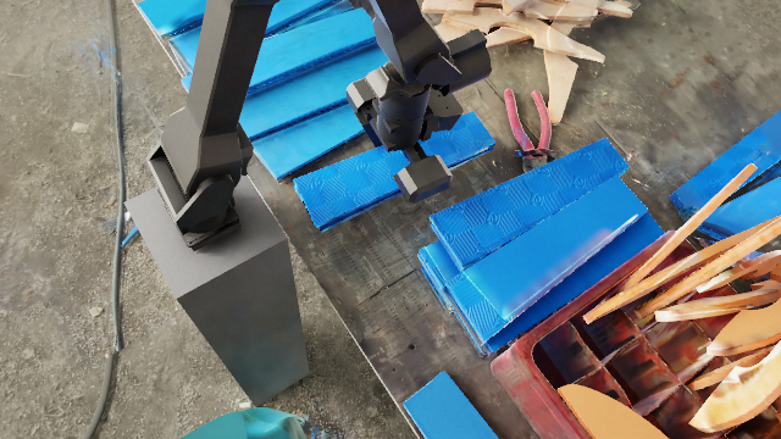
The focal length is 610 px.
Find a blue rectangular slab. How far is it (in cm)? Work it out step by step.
Location: (544, 244)
Edge pixels: (527, 231), (564, 278)
Apparent size = √((564 - 527)² + (278 - 231)²) = 60 px
Physical size ≈ 7.3 cm
Depth = focal length · physical size / apparent size = 610 · 7.3 / 60 = 74.2 cm
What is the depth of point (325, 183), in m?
0.829
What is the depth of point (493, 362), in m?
0.779
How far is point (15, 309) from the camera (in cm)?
141.6
